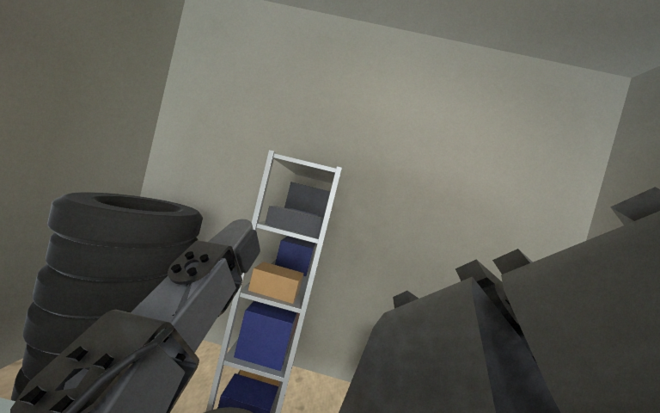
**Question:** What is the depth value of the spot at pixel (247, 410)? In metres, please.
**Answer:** I'd say 1.16m.

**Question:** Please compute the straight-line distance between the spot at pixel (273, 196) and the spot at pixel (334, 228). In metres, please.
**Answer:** The distance is about 0.65m.

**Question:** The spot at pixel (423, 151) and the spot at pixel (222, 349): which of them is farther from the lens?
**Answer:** Probably the spot at pixel (423, 151).

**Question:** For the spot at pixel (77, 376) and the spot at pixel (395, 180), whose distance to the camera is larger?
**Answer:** My answer is the spot at pixel (395, 180).

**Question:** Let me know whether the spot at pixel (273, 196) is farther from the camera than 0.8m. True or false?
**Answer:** true

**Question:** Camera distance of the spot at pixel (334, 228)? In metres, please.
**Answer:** 1.87m or so.

